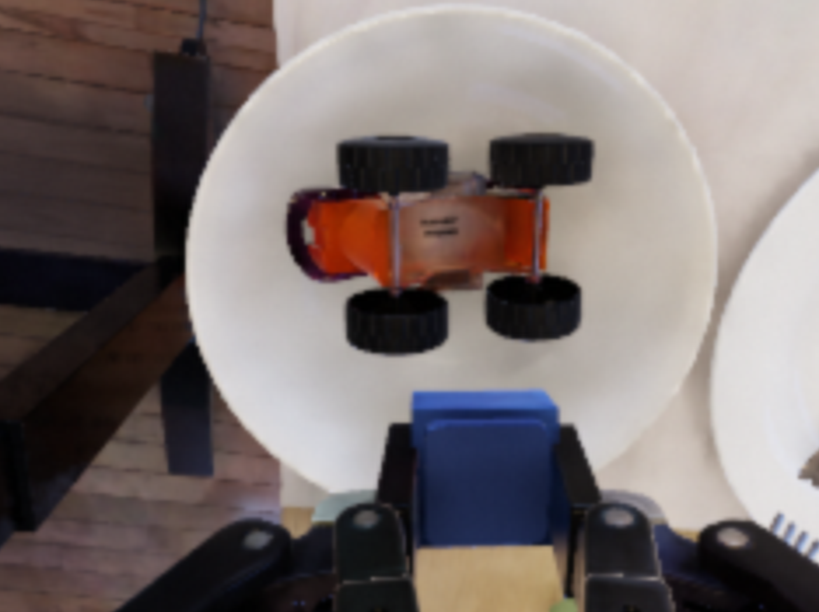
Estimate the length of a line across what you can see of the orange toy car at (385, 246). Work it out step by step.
True span ≈ 7.2 cm
Edge pixels: (290, 248), (545, 243)
Apparent span = sqrt((545 - 290)^2 + (248 - 243)^2) = 255 px
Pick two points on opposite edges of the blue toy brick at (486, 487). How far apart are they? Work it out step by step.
True span ≈ 3.3 cm
Edge pixels: (483, 392), (488, 545)
Apparent span = sqrt((488 - 483)^2 + (545 - 392)^2) = 153 px
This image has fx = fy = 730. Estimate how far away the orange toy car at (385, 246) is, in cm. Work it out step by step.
Distance = focal length * true span / apparent span = 730 * 7.2 / 255 = 20.6 cm
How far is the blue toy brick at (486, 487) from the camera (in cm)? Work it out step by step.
Distance = focal length * true span / apparent span = 730 * 3.3 / 153 = 15.7 cm
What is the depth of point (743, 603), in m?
0.12
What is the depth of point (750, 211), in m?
0.23
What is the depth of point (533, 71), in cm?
18.5
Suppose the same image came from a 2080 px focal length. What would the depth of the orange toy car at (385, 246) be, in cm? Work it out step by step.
Distance = focal length * true span / apparent span = 2080 * 7.2 / 255 = 58.7 cm
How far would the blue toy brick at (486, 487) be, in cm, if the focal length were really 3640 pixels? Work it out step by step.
Distance = focal length * true span / apparent span = 3640 * 3.3 / 153 = 78.5 cm
